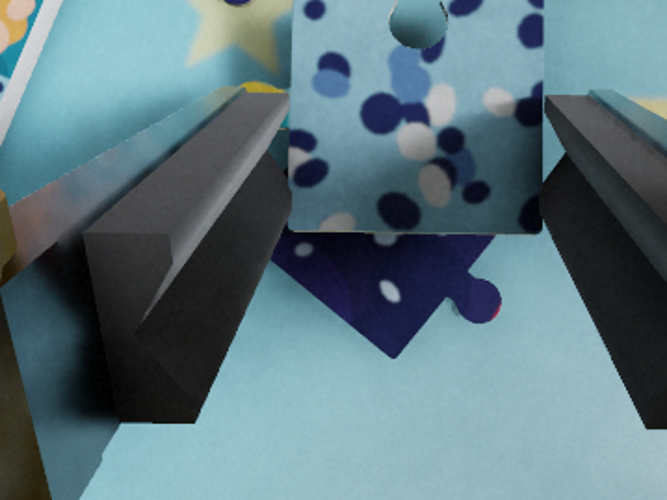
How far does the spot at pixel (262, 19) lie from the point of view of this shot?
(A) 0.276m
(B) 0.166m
(B) 0.166m
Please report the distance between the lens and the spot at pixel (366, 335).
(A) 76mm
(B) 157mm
(B) 157mm
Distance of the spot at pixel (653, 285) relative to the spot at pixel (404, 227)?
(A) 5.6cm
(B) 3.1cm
(A) 5.6cm
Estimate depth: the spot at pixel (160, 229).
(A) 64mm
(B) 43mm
(A) 64mm
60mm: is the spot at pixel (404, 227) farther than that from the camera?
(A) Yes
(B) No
(A) Yes
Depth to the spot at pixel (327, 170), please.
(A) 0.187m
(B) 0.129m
(B) 0.129m
